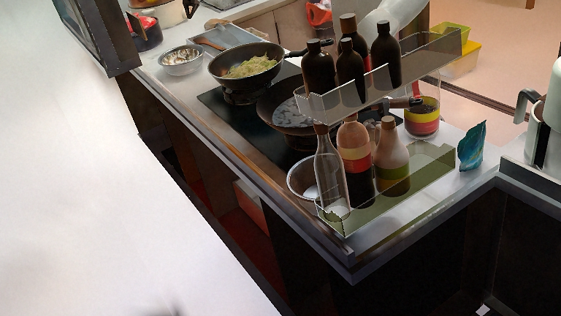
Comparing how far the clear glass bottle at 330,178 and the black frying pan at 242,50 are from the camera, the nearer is the clear glass bottle.
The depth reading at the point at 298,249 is 167 centimetres.
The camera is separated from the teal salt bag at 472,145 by 117 centimetres.
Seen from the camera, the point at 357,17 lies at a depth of 183 centimetres.
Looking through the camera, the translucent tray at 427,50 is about 91 centimetres away.
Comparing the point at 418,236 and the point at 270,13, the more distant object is the point at 270,13.
